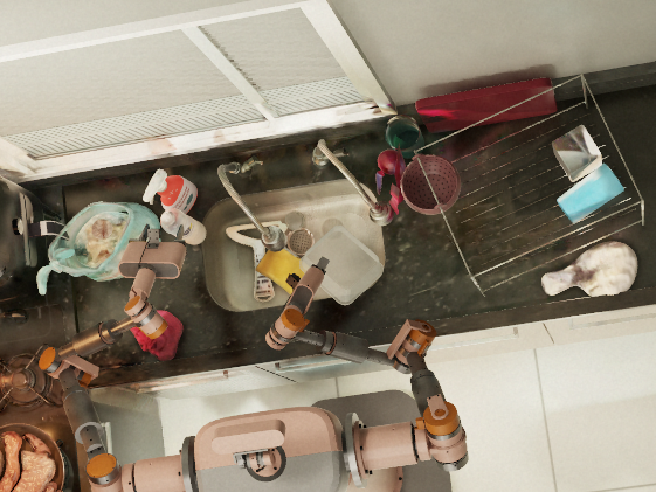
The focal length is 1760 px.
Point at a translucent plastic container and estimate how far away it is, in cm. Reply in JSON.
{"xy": [344, 265], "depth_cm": 429.6}
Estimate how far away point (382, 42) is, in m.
3.779
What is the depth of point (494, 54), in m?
3.980
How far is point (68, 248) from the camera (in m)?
4.370
